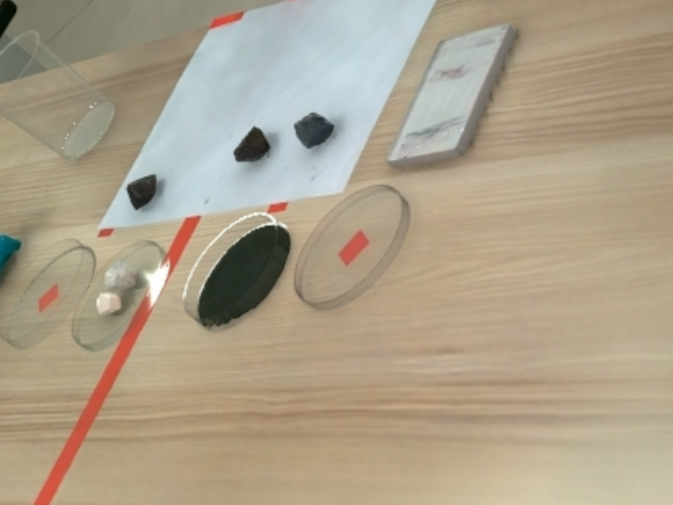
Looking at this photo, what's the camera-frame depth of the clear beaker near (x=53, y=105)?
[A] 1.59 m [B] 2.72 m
[A]

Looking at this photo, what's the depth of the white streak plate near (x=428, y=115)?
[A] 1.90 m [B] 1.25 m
[B]

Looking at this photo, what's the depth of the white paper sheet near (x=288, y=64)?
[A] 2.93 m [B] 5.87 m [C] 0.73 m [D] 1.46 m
[D]

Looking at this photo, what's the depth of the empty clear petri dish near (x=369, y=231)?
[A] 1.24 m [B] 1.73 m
[A]

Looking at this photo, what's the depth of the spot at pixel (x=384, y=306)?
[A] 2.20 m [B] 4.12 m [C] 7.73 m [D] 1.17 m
[D]

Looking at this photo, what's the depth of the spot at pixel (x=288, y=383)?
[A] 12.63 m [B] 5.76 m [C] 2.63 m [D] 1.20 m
[D]

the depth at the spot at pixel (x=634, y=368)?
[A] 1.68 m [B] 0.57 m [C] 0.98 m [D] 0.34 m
[C]

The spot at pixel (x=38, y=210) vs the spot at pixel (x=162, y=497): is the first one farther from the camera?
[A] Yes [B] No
[A]

